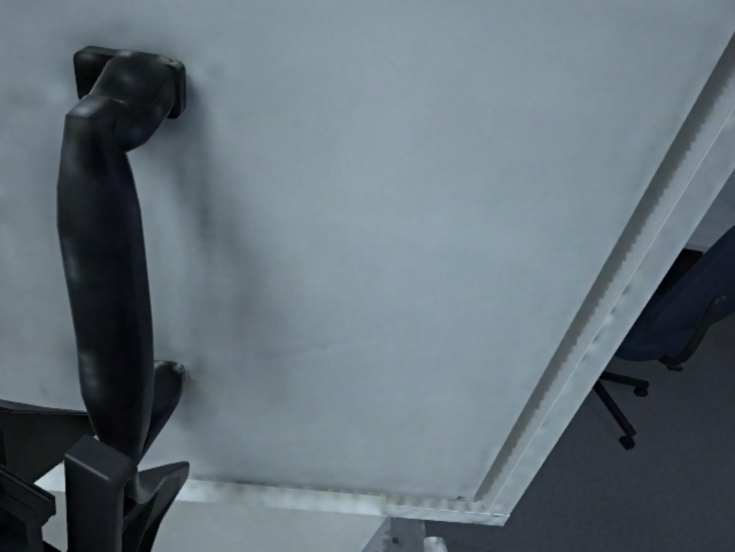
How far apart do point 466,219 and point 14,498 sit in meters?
0.216

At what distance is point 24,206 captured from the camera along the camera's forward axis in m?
0.263

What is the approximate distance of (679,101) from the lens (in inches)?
9.77

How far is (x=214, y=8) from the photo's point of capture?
217 millimetres

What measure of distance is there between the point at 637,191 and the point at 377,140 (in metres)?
0.135

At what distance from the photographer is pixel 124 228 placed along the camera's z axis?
20.9 centimetres

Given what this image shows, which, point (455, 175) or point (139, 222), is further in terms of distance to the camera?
point (455, 175)

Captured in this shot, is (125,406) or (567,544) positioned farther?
(567,544)

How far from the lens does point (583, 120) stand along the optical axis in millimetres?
251

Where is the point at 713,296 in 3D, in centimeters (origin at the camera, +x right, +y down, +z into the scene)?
(115.5, 6.7, 181.5)

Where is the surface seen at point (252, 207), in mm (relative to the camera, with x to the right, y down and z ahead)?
(-57, -34, 269)

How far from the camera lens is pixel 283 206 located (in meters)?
0.269

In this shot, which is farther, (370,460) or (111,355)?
(370,460)

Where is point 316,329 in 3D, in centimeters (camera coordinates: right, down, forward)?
(-3.0, 3.1, 31.6)

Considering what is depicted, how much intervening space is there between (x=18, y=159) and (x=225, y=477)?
9.93 inches

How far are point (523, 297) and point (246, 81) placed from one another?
18.6cm

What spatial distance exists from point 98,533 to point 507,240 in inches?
8.68

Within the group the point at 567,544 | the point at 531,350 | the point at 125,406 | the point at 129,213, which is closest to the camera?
the point at 129,213

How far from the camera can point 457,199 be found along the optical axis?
0.272 metres

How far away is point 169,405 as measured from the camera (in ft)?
1.018

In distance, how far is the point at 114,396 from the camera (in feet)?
0.830

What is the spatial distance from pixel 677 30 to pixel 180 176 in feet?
0.749

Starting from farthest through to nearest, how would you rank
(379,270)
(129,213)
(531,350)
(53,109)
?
(531,350) → (379,270) → (53,109) → (129,213)
